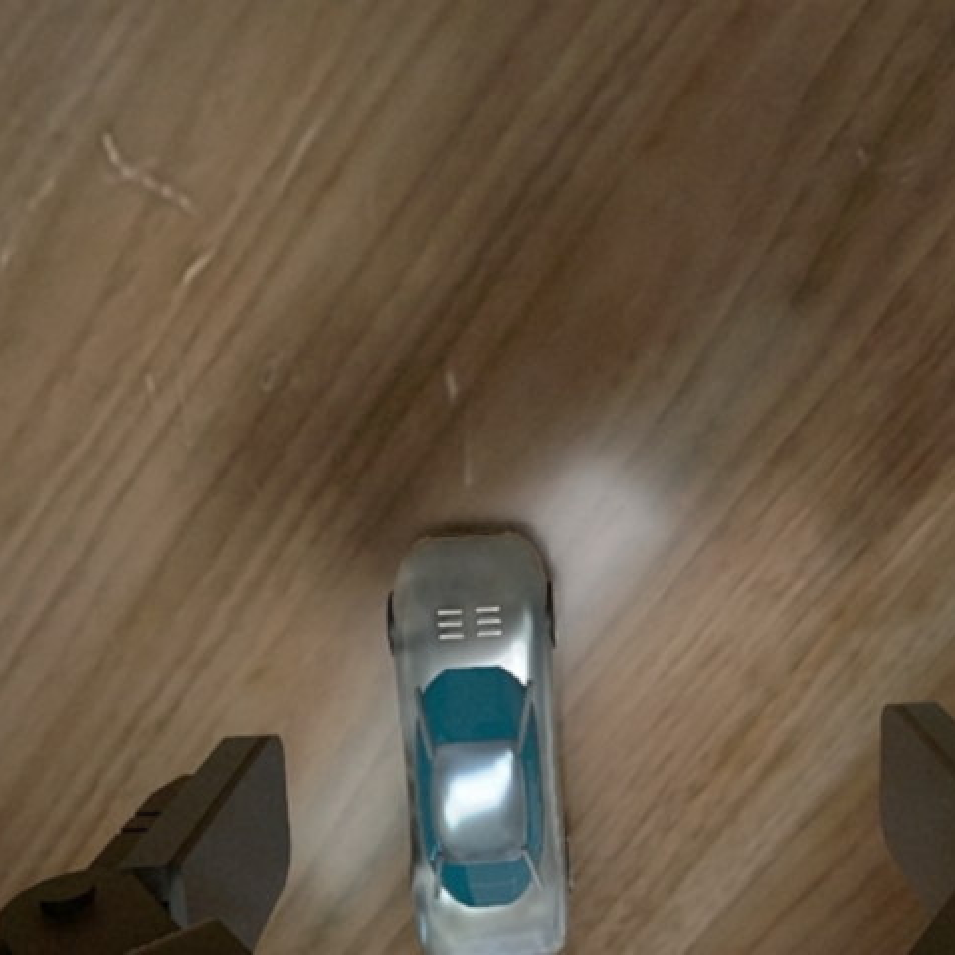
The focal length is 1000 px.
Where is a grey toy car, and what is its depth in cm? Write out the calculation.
Location: (454, 601)
Edges: (404, 749), (556, 740)
Span in pixels = √((556 − 404)² + (749 − 740)²) = 152 px
Actual span ≈ 3.0 cm
Distance from the camera = focal length × actual span / span in pixels = 1000 × 3.0 / 152 = 19.7 cm
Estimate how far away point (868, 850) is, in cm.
22.2
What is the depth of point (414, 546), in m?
0.198
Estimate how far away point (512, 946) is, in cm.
20.5
